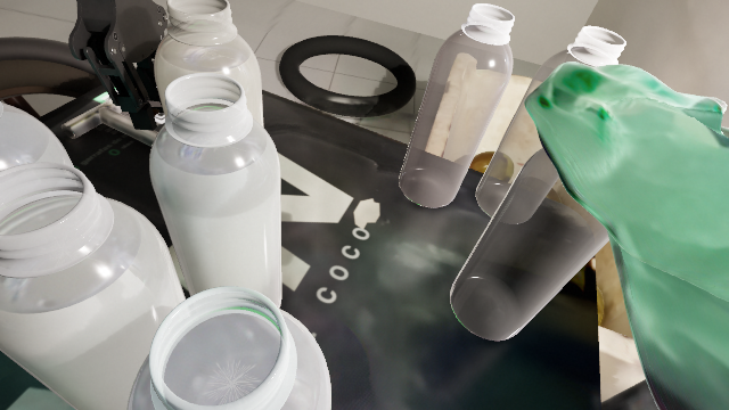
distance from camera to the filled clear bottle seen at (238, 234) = 211 mm
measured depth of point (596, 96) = 200 mm
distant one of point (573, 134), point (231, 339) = point (573, 134)
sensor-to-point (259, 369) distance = 132 mm
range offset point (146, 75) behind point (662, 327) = 164 mm
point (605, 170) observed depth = 176 mm
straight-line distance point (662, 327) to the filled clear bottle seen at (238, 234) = 196 mm
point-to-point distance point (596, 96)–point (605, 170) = 47 mm
